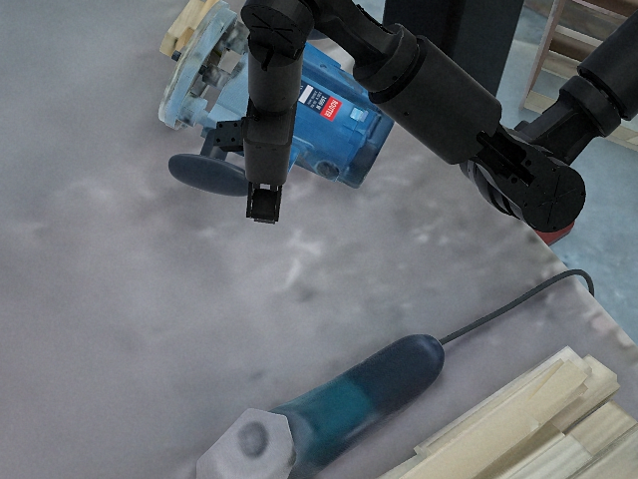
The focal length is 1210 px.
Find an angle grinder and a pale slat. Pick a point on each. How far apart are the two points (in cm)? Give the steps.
Angle grinder: at (284, 444), depth ≈ 120.3 cm
Pale slat: at (486, 446), depth ≈ 123.0 cm
Difference in the image plane ≈ 20.5 cm
Depth difference = 123.0 − 120.3 = 2.7 cm
Straight-line distance = √(difference in the image plane² + depth difference²) = √(20.5² + 2.7²) = 20.7 cm
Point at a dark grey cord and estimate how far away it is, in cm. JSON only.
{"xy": [495, 312], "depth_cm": 138.1}
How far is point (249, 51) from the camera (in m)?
1.00
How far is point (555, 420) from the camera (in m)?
1.28
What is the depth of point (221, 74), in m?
1.44
